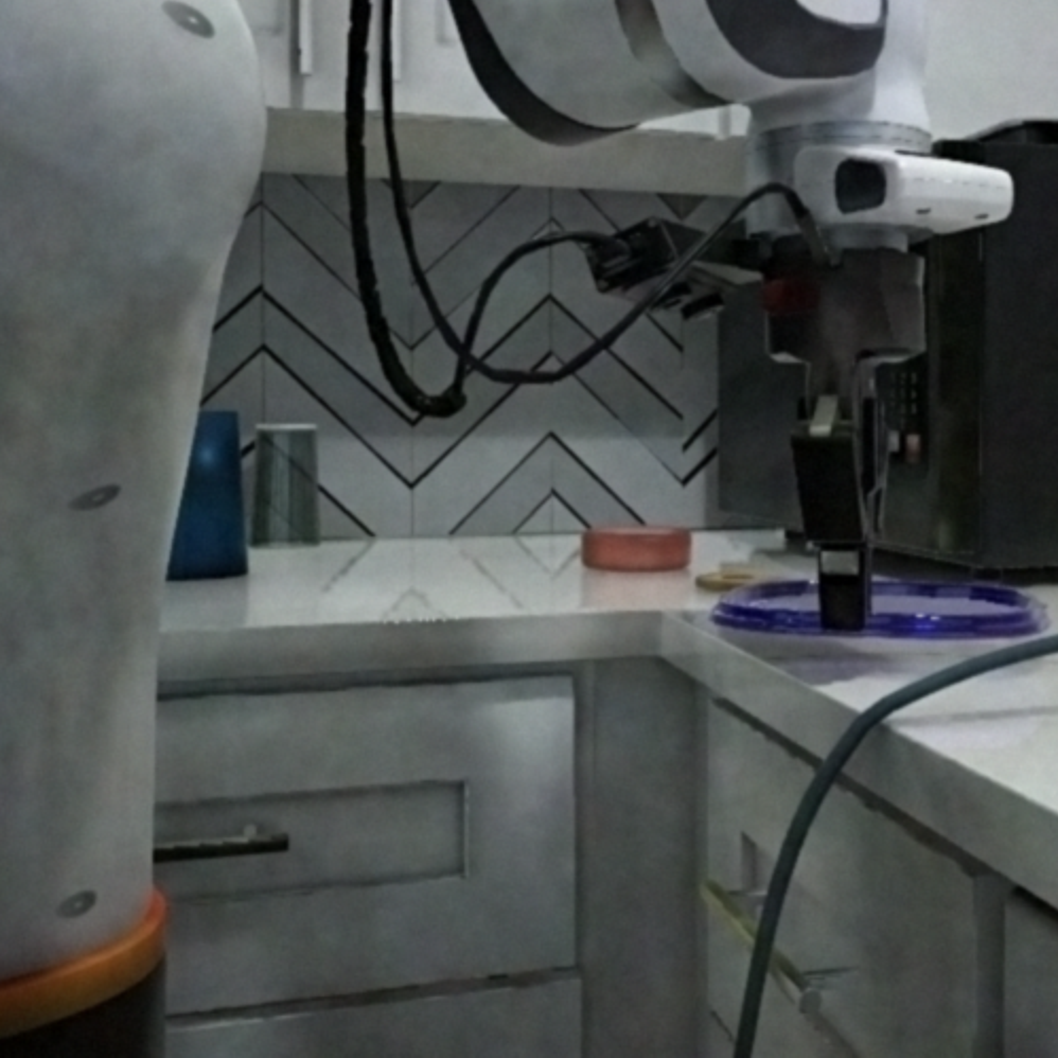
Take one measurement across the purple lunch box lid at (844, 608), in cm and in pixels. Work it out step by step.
Physical size ≈ 16.4 cm
Opposite edges: (714, 606), (1047, 613)
Size in the image = √((1047 - 714)² + (613 - 606)²) = 333 px
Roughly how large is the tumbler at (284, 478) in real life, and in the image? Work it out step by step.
Physical size ≈ 11.8 cm
Opposite edges: (284, 424), (284, 548)
Size in the image = 548 - 424 = 124 px
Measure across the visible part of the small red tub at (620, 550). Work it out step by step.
Physical size ≈ 9.0 cm
Opposite edges: (580, 548), (690, 548)
Size in the image = 690 - 580 = 110 px
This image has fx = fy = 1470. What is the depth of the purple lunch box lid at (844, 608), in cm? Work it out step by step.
Depth = focal length × physical size / size in the image = 1470 × 16.4 / 333 = 72.4 cm
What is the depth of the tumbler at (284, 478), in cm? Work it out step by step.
Depth = focal length × physical size / size in the image = 1470 × 11.8 / 124 = 139.9 cm
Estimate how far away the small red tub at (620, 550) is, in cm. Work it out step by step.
Depth = focal length × physical size / size in the image = 1470 × 9.0 / 110 = 120.3 cm
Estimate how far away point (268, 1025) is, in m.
0.887
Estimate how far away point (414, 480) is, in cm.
152.8
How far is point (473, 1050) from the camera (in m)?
0.927
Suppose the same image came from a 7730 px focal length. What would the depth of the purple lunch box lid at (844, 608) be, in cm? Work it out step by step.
Depth = focal length × physical size / size in the image = 7730 × 16.4 / 333 = 380.7 cm
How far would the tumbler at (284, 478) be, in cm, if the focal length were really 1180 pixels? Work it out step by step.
Depth = focal length × physical size / size in the image = 1180 × 11.8 / 124 = 112.3 cm
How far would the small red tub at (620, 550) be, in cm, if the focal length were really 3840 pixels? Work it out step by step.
Depth = focal length × physical size / size in the image = 3840 × 9.0 / 110 = 314.2 cm
